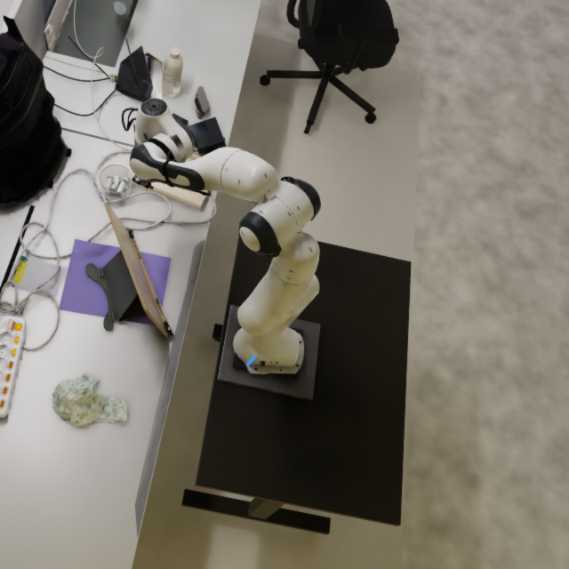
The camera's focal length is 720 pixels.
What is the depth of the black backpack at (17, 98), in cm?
225.0
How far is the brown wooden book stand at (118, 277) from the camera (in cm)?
230.1
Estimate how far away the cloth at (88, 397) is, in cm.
221.6
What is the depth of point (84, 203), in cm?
249.2
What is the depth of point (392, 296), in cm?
244.6
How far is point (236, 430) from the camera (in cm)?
215.3
